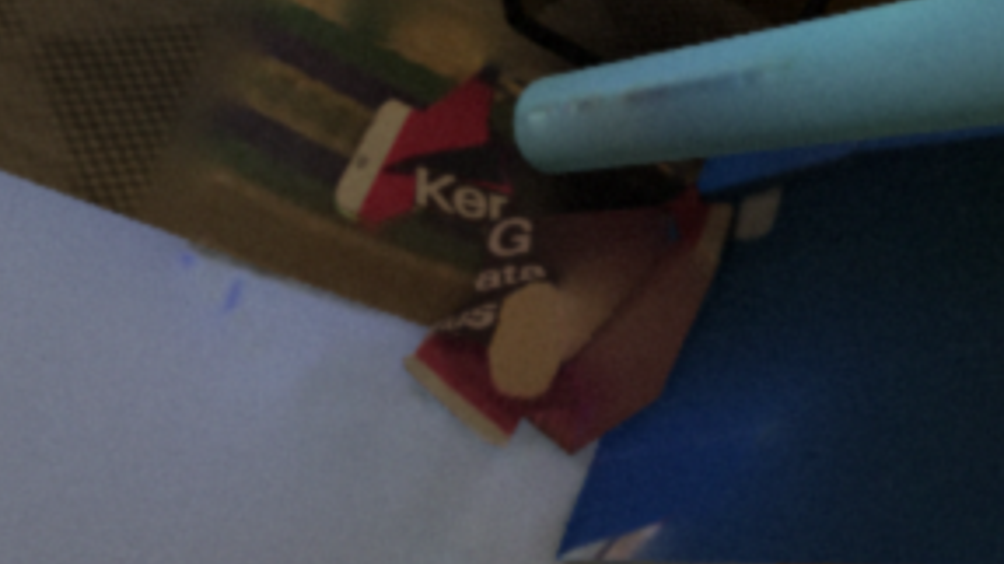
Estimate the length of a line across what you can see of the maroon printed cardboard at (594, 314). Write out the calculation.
Physical span: about 20.8 cm
Edges: (486, 248), (674, 364)
Span in pixels = sqrt((674 - 486)^2 + (364 - 248)^2) = 221 px
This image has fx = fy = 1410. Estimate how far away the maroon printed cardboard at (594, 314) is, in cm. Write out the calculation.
Distance from the camera = focal length * physical span / span in pixels = 1410 * 20.8 / 221 = 132.7 cm
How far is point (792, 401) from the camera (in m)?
1.129
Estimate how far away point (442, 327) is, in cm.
127.6
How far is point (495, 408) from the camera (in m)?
1.260
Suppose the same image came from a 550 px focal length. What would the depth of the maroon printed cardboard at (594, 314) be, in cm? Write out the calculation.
Distance from the camera = focal length * physical span / span in pixels = 550 * 20.8 / 221 = 51.8 cm
